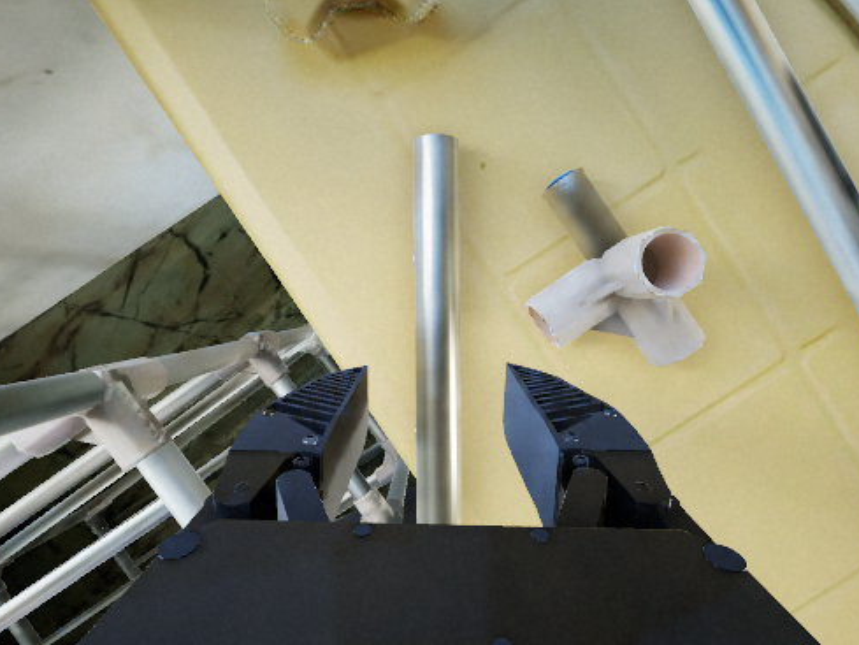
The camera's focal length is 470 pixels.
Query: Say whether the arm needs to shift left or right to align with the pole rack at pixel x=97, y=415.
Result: Left.
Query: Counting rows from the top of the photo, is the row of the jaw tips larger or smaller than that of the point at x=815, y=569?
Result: Smaller.
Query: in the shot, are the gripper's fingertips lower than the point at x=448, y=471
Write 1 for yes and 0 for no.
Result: 0.
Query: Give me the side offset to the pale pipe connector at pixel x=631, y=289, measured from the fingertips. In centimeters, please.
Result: Right: 8 cm.
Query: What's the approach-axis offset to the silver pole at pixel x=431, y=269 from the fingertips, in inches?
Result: About 2 in.
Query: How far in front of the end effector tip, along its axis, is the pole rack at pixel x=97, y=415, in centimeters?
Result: About 6 cm.
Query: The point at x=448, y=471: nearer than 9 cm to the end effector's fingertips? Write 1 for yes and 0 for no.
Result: 1
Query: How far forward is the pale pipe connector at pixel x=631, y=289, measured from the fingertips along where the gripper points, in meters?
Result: About 0.02 m.
